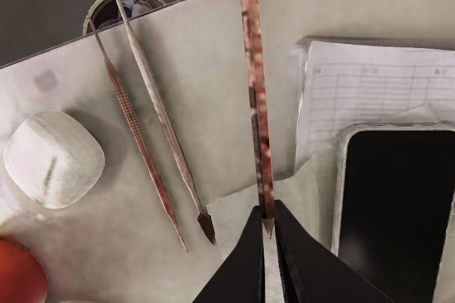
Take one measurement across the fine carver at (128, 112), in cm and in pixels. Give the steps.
Real size: about 15.9 cm
Endpoints: (88, 17), (188, 253)
Apparent size = sqrt((188 - 88)^2 + (253 - 17)^2) = 256 px
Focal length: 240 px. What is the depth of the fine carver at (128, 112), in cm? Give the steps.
Distance = focal length * real size / apparent size = 240 * 15.9 / 256 = 14.9 cm
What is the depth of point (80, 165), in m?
0.138
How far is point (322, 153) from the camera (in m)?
0.154
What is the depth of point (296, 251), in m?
0.065
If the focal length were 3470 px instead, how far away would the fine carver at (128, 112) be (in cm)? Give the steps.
Distance = focal length * real size / apparent size = 3470 * 15.9 / 256 = 215.5 cm
